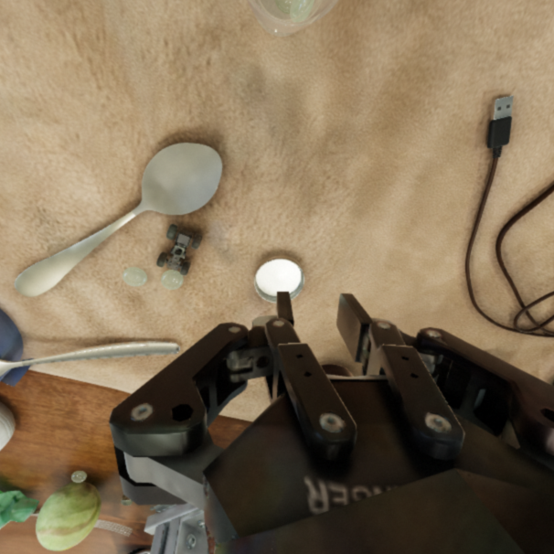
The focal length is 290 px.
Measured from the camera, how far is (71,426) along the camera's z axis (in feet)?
1.067

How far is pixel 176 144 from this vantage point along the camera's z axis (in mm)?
190

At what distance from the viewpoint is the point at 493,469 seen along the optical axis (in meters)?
0.066

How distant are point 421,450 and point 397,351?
3.5cm

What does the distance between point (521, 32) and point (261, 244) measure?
217 mm

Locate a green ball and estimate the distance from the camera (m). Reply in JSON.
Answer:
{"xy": [68, 509], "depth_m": 0.329}

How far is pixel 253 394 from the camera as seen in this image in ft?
1.053

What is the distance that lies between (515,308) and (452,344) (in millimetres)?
247

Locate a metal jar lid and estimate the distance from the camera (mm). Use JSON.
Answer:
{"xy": [282, 271], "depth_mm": 251}

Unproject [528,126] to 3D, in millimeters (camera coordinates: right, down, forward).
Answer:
(182, -108, 215)

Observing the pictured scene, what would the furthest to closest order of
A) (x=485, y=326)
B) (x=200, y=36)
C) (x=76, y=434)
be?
1. (x=76, y=434)
2. (x=485, y=326)
3. (x=200, y=36)

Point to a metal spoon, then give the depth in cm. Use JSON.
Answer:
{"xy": [196, 178], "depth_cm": 20.8}

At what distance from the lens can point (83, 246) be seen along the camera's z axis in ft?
0.736

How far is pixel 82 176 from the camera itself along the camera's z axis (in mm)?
207

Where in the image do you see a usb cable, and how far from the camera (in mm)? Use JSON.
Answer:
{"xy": [500, 131], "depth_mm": 208}

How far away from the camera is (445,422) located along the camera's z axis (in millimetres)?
70

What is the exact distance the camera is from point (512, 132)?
0.216 metres

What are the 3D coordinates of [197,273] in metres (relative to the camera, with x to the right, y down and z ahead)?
(-0.068, -0.002, 0.248)

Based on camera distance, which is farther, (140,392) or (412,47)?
(412,47)

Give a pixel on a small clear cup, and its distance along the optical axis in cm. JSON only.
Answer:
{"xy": [276, 23], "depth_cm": 13.1}

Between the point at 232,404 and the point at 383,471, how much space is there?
11.42 inches

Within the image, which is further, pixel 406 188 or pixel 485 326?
pixel 485 326
